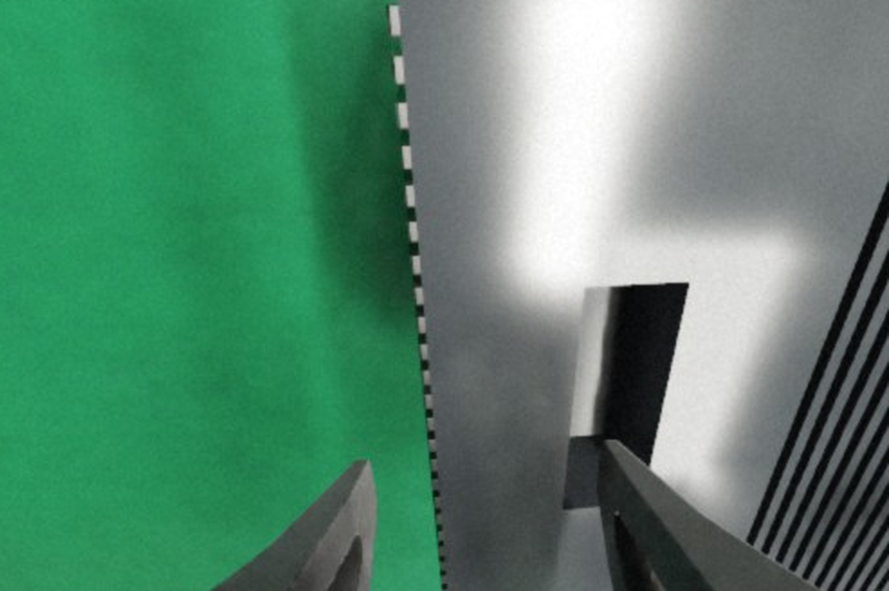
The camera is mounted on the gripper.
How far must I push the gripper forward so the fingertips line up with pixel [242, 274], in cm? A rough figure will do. 17
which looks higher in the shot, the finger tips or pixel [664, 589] the finger tips
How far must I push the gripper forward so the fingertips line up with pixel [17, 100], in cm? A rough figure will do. 16
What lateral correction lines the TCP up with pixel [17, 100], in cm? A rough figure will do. left 19
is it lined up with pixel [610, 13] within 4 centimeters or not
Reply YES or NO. NO
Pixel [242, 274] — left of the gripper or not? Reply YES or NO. YES
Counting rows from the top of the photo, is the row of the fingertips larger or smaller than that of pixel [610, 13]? larger
